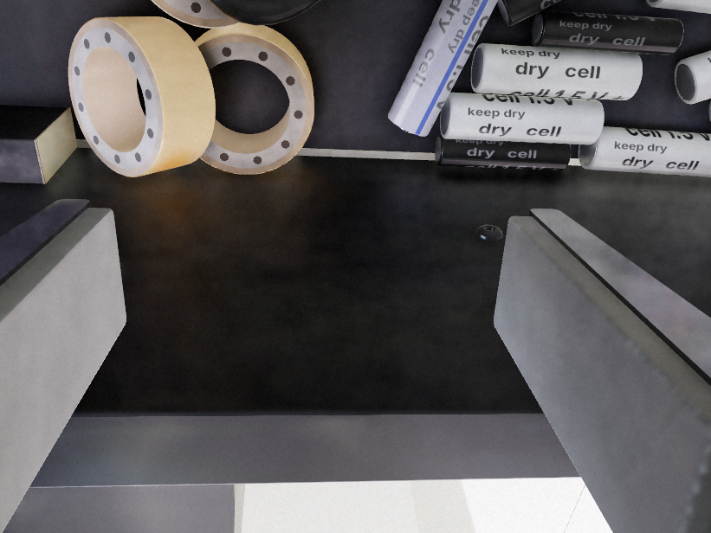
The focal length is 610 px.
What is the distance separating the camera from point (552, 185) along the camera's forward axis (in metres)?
0.196

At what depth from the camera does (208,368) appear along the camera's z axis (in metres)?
0.110

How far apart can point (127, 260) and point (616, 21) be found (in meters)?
0.153

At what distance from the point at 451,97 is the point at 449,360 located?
0.329 ft

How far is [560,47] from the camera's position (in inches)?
7.25

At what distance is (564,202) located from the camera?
18.6 cm

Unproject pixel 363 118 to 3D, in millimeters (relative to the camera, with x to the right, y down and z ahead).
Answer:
(2, -48, 199)

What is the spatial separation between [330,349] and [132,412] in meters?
0.037

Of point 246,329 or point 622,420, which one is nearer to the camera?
point 622,420

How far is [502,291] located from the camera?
8.8 cm

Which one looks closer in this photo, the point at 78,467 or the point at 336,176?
the point at 78,467

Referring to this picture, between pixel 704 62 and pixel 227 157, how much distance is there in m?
0.147

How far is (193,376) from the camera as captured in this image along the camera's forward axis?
0.353 feet

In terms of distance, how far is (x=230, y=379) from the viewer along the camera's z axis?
0.108 m

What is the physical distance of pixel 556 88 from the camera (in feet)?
0.608

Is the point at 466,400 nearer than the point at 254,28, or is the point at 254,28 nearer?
the point at 466,400

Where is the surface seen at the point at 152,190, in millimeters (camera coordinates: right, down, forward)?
(-57, -21, 172)
